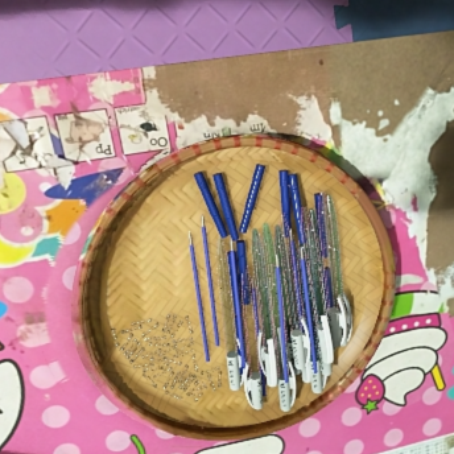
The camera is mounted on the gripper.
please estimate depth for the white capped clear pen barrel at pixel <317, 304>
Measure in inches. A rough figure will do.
13 inches

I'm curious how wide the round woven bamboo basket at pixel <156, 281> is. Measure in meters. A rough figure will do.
0.27 meters

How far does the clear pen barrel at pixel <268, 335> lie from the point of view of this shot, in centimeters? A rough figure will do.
33 centimeters

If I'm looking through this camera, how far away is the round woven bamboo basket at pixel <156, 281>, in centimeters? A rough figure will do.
32 centimeters

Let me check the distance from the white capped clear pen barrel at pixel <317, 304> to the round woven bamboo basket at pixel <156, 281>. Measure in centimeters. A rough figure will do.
13 centimeters

